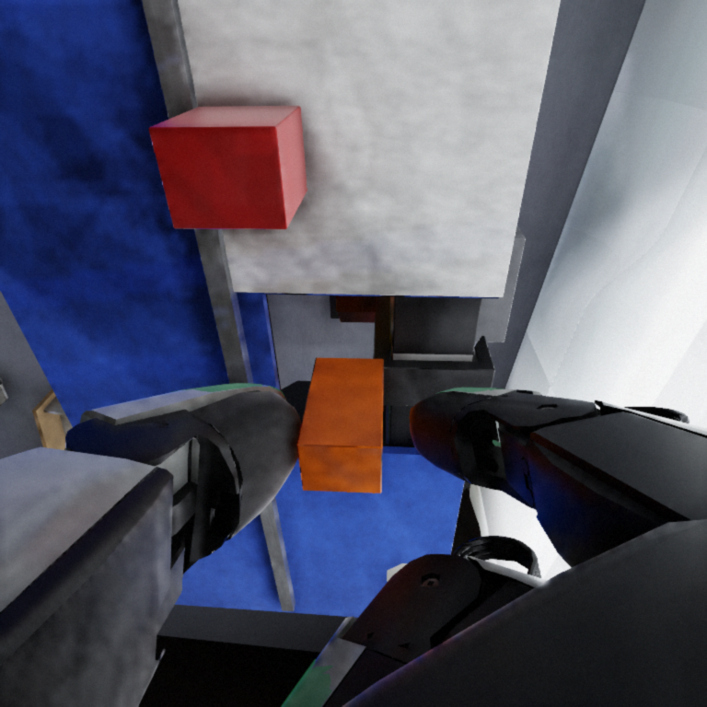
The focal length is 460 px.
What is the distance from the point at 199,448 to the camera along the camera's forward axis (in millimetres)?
83

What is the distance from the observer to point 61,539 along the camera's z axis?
4.8 cm

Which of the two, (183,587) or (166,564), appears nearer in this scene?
(166,564)

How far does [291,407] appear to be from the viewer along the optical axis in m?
0.111

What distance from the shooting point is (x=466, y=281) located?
0.104m

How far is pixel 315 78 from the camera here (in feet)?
0.273

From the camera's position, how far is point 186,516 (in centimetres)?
8.3

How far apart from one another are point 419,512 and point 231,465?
9.5cm

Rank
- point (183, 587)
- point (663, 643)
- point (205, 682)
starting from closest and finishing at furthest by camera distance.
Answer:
point (663, 643) < point (183, 587) < point (205, 682)

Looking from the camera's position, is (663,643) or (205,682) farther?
(205,682)

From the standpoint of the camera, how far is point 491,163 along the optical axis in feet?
0.293

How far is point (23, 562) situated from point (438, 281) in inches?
3.45

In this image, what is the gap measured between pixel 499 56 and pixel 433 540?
152 millimetres

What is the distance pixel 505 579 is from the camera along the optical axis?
0.238 feet

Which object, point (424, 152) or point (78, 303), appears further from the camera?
point (78, 303)

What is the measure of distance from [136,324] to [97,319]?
11mm

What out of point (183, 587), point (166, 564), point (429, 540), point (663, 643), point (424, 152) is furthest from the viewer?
point (183, 587)

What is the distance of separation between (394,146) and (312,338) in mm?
275

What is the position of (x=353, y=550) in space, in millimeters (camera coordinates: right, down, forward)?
(0, 76, 178)

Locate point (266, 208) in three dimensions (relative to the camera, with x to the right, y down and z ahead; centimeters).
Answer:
(-1.4, -2.4, 7.6)

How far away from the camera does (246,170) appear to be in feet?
0.237

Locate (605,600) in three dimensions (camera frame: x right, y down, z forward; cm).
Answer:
(1.3, 1.3, 2.3)

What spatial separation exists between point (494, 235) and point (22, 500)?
9.2cm
